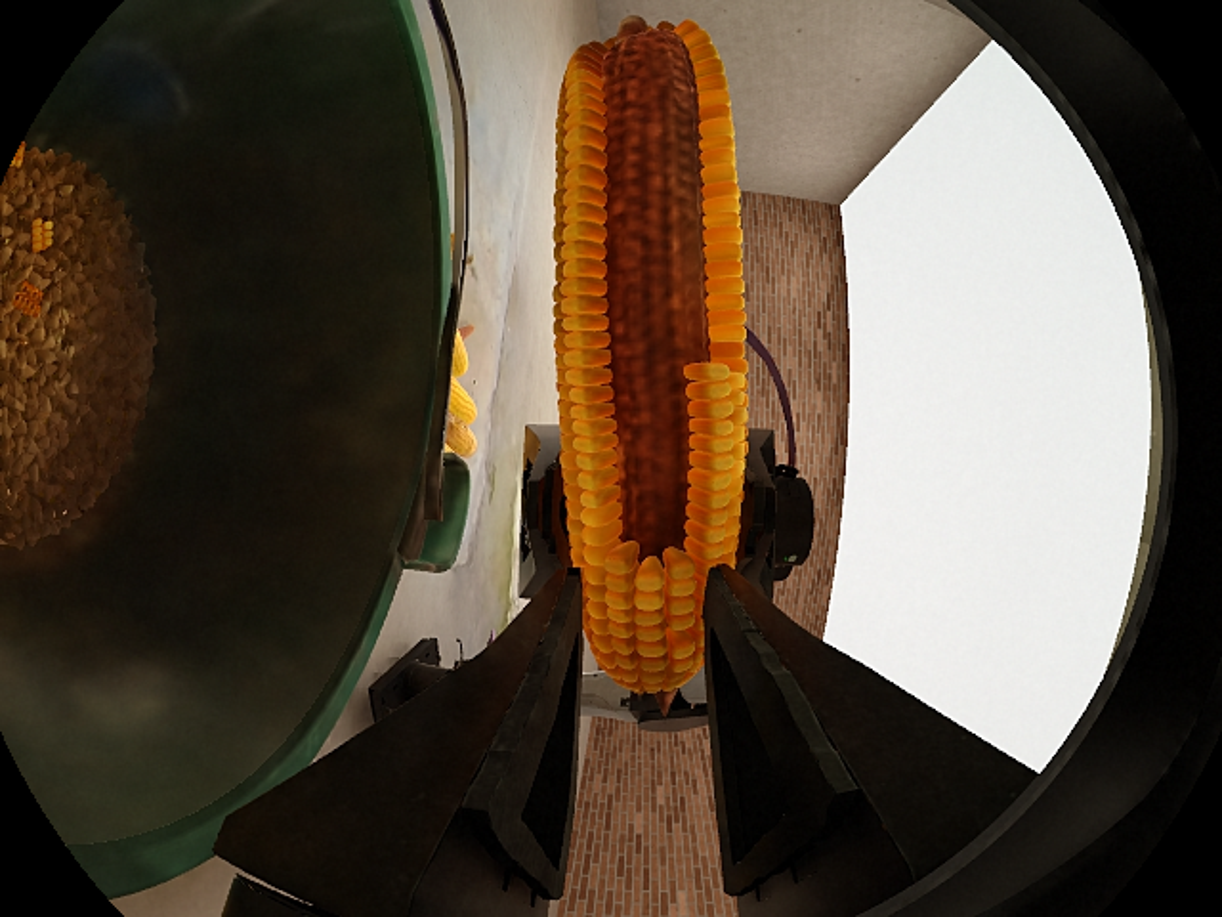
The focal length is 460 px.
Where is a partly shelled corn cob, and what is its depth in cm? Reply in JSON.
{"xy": [621, 384], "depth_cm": 10.3}
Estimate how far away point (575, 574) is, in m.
0.094
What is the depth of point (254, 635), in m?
0.139
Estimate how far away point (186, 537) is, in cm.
16.4
